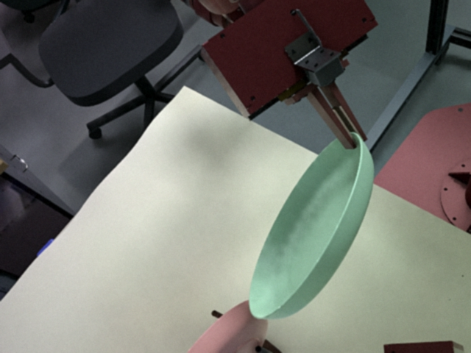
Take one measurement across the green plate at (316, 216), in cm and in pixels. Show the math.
Actual span ≈ 18.2 cm
Edge pixels: (266, 319), (362, 141)
Span in the image = sqrt((362 - 266)^2 + (319 - 141)^2) = 202 px
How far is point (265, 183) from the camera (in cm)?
78.7
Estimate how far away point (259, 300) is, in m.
0.453
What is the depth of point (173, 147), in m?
0.878
